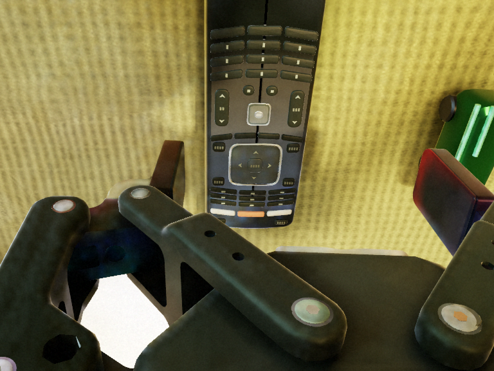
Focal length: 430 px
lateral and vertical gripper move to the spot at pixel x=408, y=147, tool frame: right by 2.9 inches, then down by 1.2 inches
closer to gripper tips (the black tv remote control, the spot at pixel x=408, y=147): black tv remote control
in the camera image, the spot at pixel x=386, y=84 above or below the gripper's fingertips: above
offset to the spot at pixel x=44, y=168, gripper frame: left by 5.2 inches, then down by 1.6 inches, then forward by 2.4 inches
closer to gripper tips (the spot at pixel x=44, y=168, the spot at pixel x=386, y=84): spot at pixel x=386, y=84
